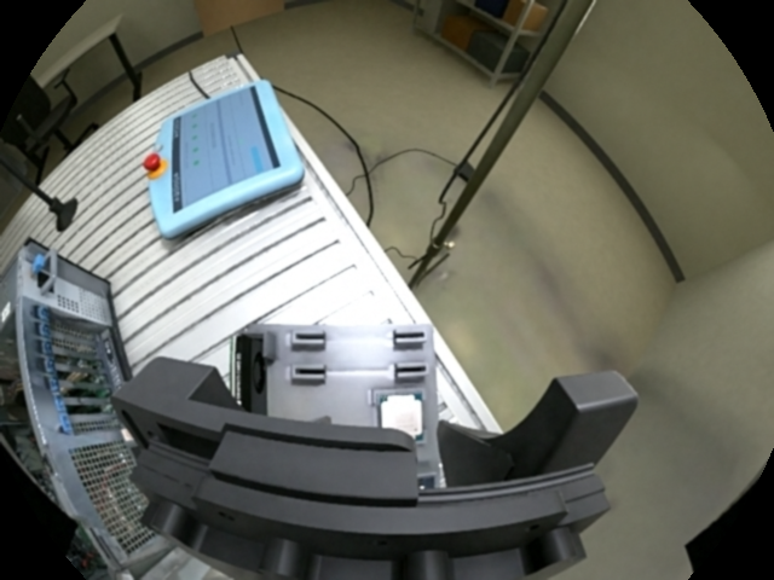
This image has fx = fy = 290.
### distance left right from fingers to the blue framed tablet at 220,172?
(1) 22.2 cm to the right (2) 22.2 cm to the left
2

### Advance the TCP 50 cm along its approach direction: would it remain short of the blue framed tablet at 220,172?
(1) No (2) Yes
1

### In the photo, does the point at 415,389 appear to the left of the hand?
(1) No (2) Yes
1

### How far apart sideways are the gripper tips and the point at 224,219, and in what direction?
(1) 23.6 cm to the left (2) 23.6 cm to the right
1

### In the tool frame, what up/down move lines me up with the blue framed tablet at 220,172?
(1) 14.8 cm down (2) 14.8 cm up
2

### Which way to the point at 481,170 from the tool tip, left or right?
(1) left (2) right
2

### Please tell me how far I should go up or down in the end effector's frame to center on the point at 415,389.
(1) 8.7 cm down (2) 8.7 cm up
1

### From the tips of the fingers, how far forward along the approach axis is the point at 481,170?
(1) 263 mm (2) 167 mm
1

